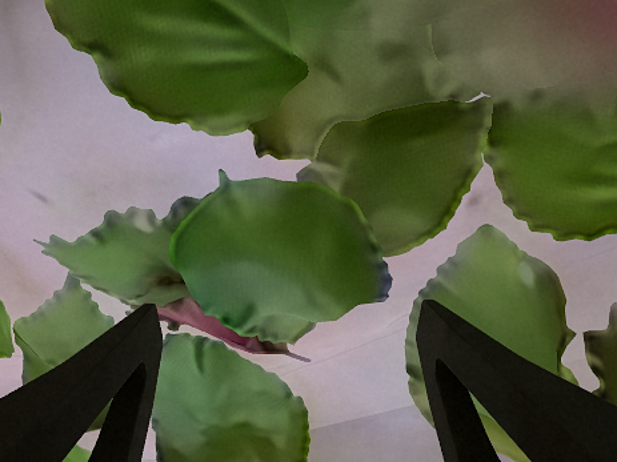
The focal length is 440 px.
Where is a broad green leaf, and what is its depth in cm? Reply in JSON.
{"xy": [267, 245], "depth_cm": 11.9}
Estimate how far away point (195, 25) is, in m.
0.11
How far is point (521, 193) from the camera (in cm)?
11.5
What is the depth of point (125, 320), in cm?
10.1
